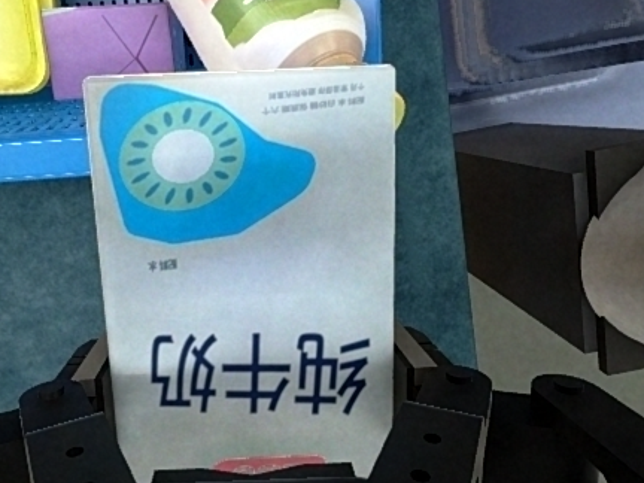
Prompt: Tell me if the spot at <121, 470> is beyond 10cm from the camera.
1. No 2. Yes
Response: 1.

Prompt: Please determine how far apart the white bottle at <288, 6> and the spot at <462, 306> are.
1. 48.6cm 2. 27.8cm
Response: 2.

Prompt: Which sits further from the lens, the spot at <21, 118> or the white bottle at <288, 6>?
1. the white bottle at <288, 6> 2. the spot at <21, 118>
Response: 2.

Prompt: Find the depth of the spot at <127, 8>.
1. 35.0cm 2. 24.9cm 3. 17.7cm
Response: 2.

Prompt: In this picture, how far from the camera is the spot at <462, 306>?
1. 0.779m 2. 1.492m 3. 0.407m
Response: 3.

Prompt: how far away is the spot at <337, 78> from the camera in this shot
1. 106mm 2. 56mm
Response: 1.

